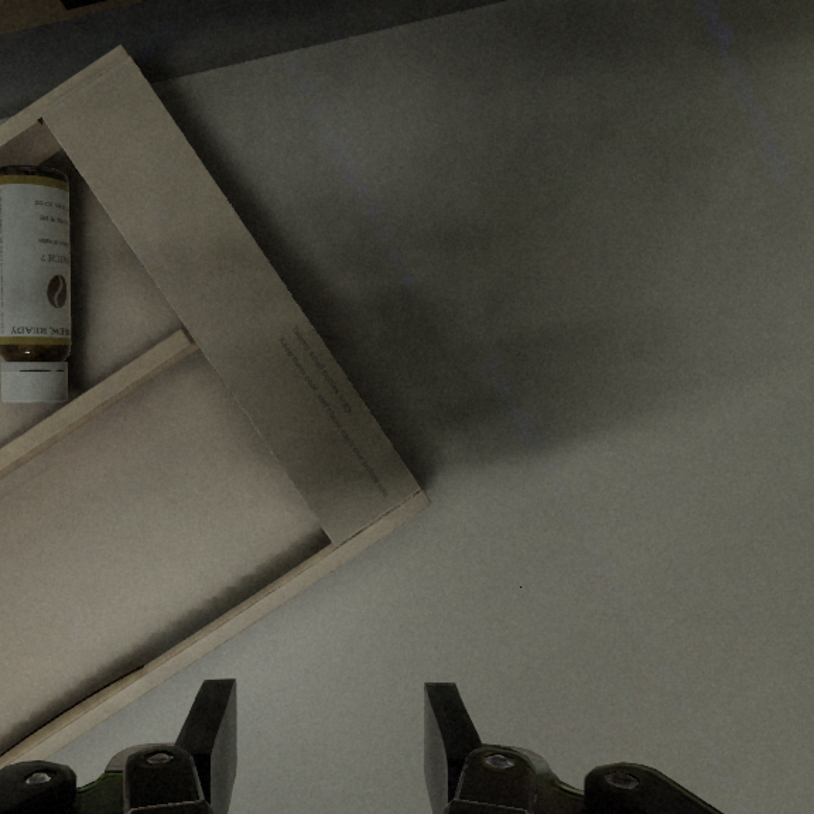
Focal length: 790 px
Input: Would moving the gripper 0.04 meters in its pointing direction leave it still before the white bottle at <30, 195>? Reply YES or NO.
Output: YES
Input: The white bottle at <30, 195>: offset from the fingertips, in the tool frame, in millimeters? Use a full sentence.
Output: Move the gripper 97 millimeters left, 137 millimeters up and 83 millimeters forward.
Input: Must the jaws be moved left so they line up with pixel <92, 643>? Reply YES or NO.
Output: YES
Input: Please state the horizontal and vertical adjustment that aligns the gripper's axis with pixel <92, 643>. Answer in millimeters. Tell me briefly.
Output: You'd move 88 millimeters left and 20 millimeters down.
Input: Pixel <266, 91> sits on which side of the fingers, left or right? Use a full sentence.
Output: Relative to the end effector, pixel <266, 91> falls on the left.
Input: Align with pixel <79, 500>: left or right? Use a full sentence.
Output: Compared with the jaws, pixel <79, 500> is off to the left.
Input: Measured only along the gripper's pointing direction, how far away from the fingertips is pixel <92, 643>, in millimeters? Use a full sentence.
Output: Only counting the approach direction, pixel <92, 643> is forward of the fingertip plane by 113 millimeters.
